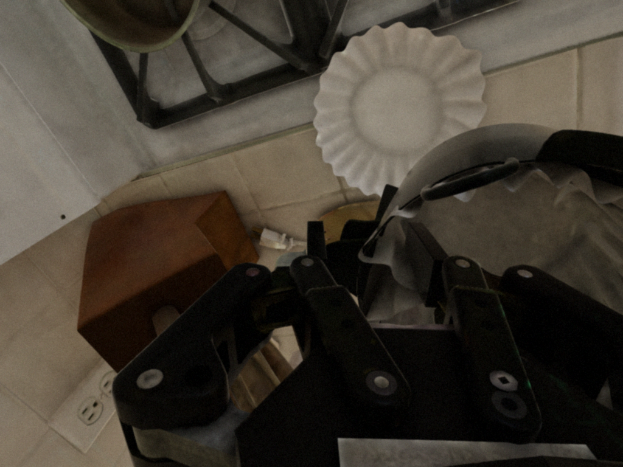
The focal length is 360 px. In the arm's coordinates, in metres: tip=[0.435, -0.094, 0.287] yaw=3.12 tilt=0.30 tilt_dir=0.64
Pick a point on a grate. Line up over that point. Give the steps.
Grate: at (151, 118)
Going straight down, the gripper lands at: (391, 106)
Error right in the image ≈ -0.270 m
Error up in the image ≈ -0.038 m
Image right, in the arm's axes = (cos(yaw), sin(yaw)) = (cos(3.12), sin(3.12)) = (-1.000, 0.022)
Image up, in the arm's axes = (-sin(yaw), cos(yaw)) = (-0.022, -1.000)
Move = error right * image right + error up * image up = -0.270 * (-1.000, 0.022) + (-0.038) * (-0.022, -1.000) = (0.271, 0.032) m
New position = tip + move = (0.435, -0.094) + (0.271, 0.032) = (0.706, -0.062) m
Distance to move = sqrt(0.271^2 + 0.032^2) = 0.273 m
Lined up to begin with (within 0.02 m)? 0.273 >= 0.02, so no
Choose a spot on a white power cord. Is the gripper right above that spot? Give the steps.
White power cord: at (275, 238)
Going straight down, the gripper lands at: (391, 106)
Error right in the image ≈ -0.119 m
Error up in the image ≈ -0.170 m
Image right, in the arm's axes = (cos(yaw), sin(yaw)) = (cos(3.12), sin(3.12)) = (-1.000, 0.022)
Image up, in the arm's axes = (-sin(yaw), cos(yaw)) = (-0.022, -1.000)
Move = error right * image right + error up * image up = -0.119 * (-1.000, 0.022) + (-0.170) * (-0.022, -1.000) = (0.123, 0.167) m
New position = tip + move = (0.435, -0.094) + (0.123, 0.167) = (0.558, 0.073) m
Distance to move = sqrt(0.123^2 + 0.167^2) = 0.207 m
Lined up (within 0.02 m)? 0.207 >= 0.02, so no
